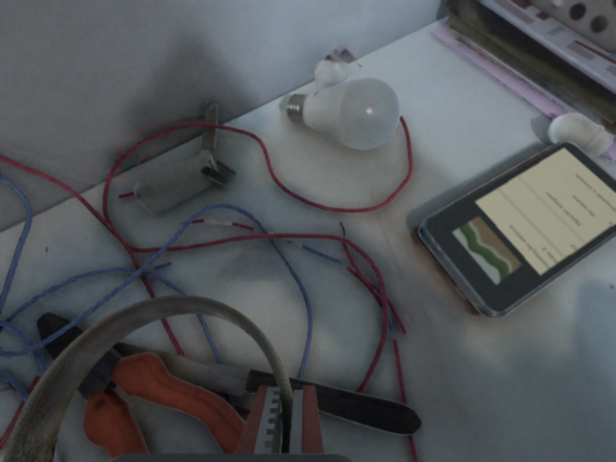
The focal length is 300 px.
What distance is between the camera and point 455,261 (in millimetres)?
211

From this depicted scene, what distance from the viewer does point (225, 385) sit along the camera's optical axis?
0.620 feet

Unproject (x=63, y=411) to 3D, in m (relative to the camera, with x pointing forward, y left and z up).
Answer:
(0.104, 0.084, -0.062)

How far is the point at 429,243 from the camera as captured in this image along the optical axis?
22.0 cm

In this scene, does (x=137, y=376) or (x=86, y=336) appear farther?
(x=137, y=376)

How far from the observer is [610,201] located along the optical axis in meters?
0.233

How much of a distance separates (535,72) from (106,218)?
16.27 inches

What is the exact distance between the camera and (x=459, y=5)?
31.3 centimetres

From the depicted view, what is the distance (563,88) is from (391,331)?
277 millimetres

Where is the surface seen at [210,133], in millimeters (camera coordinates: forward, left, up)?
(251, 81, 81)

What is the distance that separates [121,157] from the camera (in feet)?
0.790

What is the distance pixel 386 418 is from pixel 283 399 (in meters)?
0.106

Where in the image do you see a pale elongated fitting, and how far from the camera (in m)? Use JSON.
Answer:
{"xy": [182, 186], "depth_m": 0.236}

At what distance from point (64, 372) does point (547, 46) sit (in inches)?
15.94

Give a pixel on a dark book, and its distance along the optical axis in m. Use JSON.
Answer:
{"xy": [600, 102], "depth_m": 0.262}

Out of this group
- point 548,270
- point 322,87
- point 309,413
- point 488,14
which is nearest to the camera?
point 309,413

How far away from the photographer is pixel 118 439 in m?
0.169

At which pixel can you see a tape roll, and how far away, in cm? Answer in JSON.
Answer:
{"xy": [41, 420], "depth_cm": 9.5}

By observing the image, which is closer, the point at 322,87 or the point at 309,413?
the point at 309,413

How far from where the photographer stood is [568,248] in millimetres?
217

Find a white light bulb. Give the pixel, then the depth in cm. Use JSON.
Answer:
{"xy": [331, 110], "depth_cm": 24.1}
